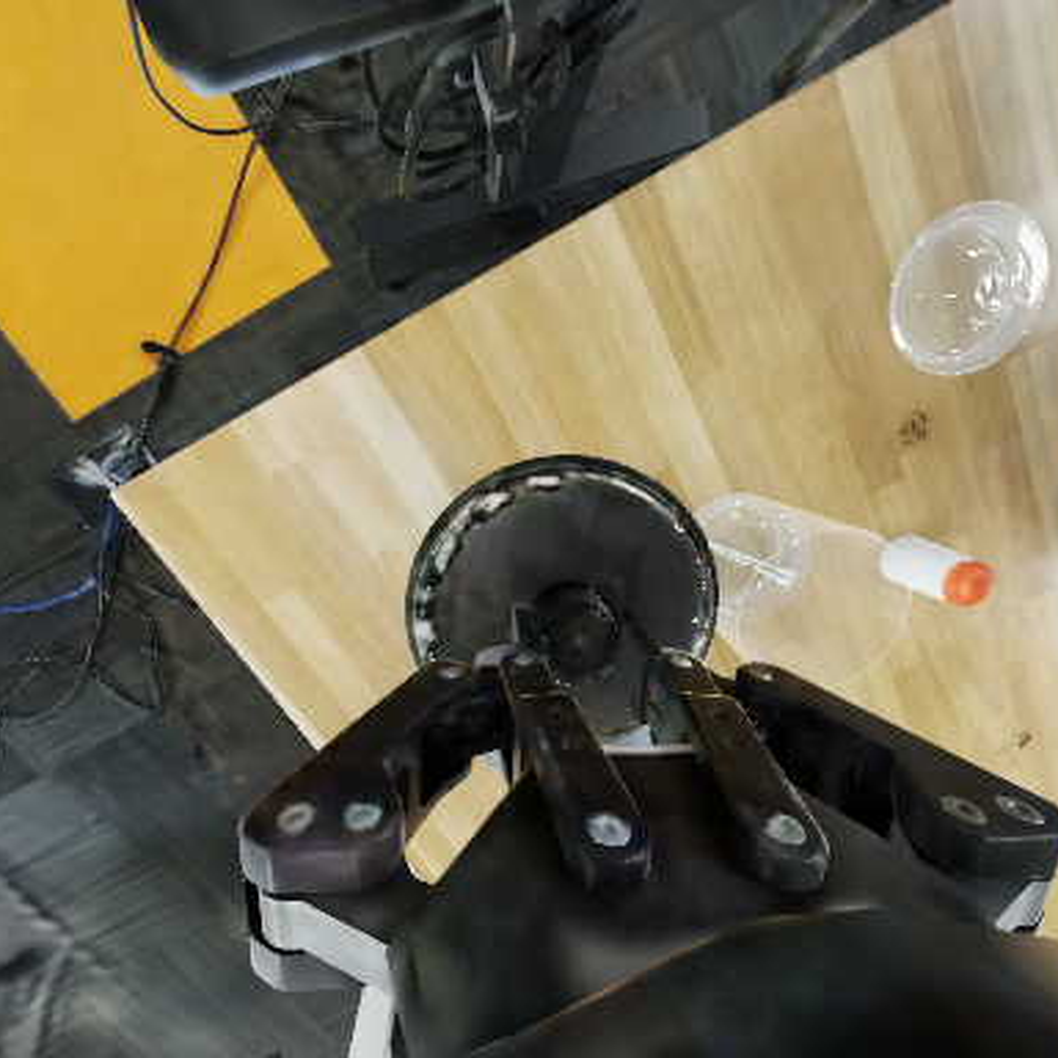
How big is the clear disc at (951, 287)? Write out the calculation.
Real size ≈ 9.4 cm
Endpoints: (893, 287), (1046, 287)
Size in pixels = 1046 − 893 = 153 px
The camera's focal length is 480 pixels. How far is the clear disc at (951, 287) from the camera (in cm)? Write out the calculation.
Distance = focal length × real size / size in pixels = 480 × 9.4 / 153 = 29.5 cm
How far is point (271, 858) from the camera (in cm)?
6.9
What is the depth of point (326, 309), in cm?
93.9
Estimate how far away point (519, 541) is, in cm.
17.1
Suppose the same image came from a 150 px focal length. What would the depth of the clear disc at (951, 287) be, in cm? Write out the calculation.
Distance = focal length × real size / size in pixels = 150 × 9.4 / 153 = 9.2 cm
